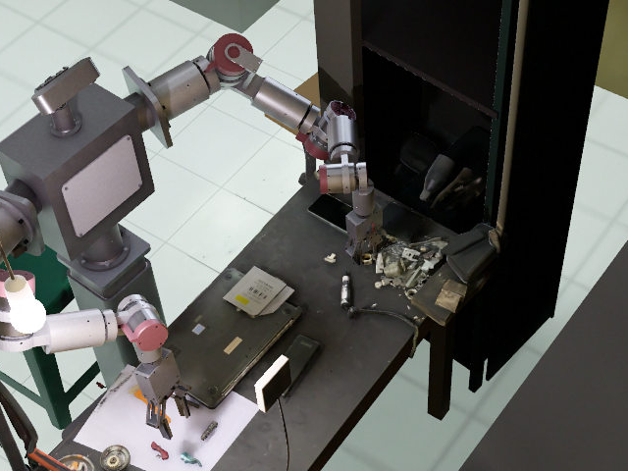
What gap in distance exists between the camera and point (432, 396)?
342.9cm

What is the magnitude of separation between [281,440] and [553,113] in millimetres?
1037

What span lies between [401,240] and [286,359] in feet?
3.089

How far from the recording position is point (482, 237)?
113.48 inches

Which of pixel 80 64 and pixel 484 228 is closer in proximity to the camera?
pixel 80 64

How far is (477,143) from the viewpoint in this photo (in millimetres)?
3315

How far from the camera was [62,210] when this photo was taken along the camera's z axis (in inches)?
99.91

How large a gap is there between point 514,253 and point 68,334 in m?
1.424

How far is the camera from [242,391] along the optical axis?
8.966 feet

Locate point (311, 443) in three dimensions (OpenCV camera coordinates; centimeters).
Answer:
(-0.6, 46.7, 263.4)

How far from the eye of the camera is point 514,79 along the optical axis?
2471 mm

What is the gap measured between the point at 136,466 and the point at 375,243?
0.762 meters

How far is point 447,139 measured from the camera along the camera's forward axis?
3.478 m

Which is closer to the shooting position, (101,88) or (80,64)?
(80,64)

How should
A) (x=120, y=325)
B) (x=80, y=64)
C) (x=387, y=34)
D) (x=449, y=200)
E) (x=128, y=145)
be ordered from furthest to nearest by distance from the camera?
1. (x=449, y=200)
2. (x=387, y=34)
3. (x=128, y=145)
4. (x=80, y=64)
5. (x=120, y=325)

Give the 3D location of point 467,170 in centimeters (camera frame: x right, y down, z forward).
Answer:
(41.0, -17.4, 312.6)

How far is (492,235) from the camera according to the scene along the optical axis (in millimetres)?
2843

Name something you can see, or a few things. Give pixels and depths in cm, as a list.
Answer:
- silver optical drive [258, 285]: 288.9 cm
